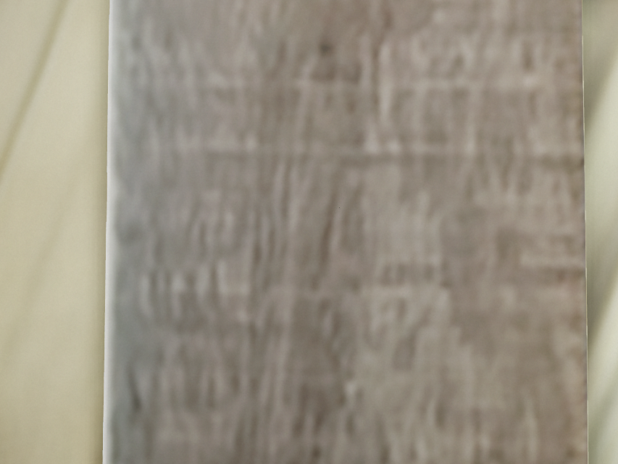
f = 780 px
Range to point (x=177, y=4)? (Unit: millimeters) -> 114
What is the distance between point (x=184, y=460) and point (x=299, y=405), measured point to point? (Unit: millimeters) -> 18
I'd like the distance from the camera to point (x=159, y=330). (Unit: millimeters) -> 113
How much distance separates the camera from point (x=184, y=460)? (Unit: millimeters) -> 112
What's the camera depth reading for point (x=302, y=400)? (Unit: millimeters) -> 111
